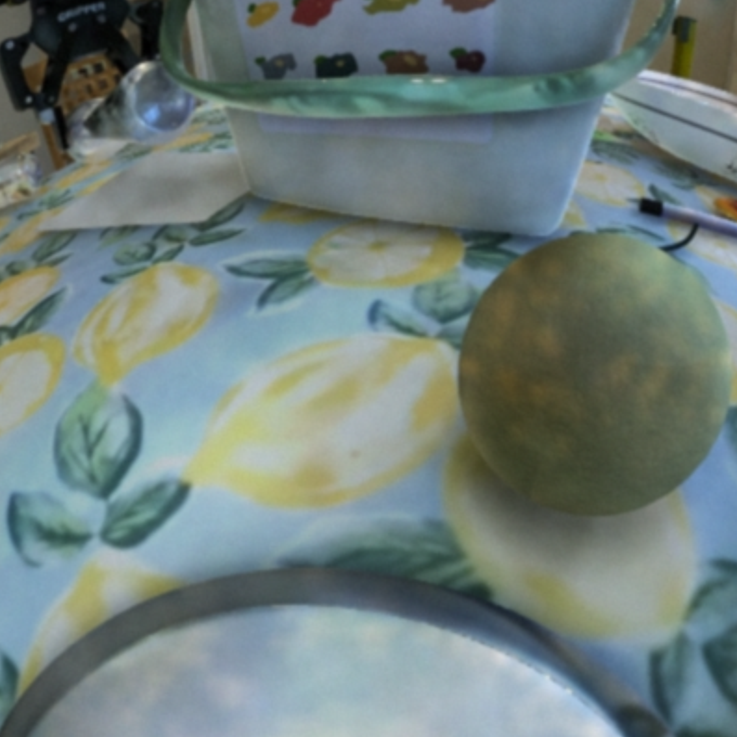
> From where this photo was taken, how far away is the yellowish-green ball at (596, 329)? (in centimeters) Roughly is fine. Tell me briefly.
Close to 7cm.
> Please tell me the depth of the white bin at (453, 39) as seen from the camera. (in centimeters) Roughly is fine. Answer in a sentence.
I'd estimate 16cm.
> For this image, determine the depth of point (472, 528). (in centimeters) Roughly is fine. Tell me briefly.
11cm or so.
